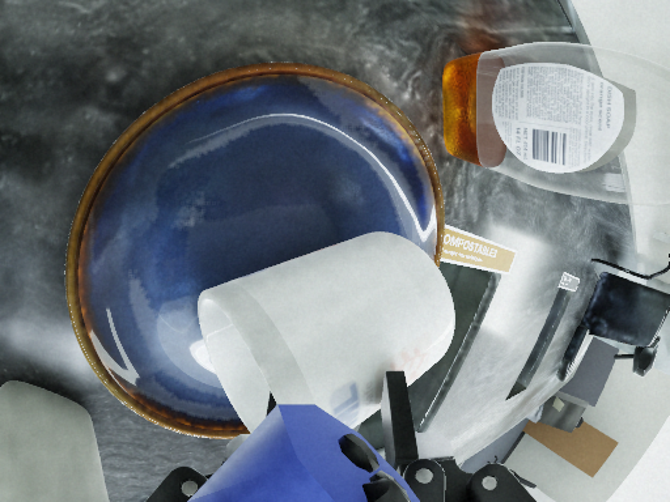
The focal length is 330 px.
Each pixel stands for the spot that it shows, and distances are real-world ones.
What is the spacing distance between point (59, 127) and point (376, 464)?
0.547 ft

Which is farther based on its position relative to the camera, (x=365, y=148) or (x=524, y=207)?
(x=524, y=207)

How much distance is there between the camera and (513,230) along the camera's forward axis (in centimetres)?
34.1

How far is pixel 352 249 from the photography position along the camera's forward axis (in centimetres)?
14.6

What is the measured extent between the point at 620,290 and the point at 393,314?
1.057 metres

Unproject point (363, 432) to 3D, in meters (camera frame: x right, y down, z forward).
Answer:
(0.037, 0.241, 0.395)

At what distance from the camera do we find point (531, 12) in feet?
0.440

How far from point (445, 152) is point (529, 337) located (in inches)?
17.81

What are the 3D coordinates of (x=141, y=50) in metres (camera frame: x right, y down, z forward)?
(-0.088, -0.092, 0.114)

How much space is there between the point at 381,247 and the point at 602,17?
202mm

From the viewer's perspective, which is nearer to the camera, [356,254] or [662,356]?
[356,254]

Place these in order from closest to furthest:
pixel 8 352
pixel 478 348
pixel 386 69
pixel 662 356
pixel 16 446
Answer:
pixel 16 446
pixel 8 352
pixel 386 69
pixel 478 348
pixel 662 356

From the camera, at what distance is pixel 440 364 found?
404 mm

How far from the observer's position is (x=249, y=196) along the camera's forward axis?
15.8 cm

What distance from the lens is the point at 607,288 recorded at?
77.9cm

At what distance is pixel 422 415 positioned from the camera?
409mm

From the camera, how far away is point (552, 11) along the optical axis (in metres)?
0.123
